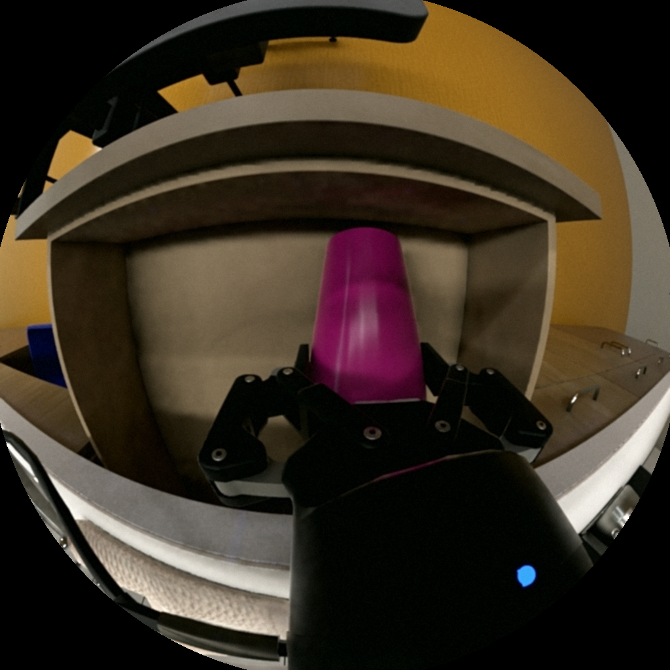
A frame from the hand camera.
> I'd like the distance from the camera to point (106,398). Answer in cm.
15.5 cm
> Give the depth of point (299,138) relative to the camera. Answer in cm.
7.2 cm
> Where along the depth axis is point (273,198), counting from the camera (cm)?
12.7 cm
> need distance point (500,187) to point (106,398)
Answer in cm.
35.6 cm
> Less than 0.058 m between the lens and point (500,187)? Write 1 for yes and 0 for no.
0
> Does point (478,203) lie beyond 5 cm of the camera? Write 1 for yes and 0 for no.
1
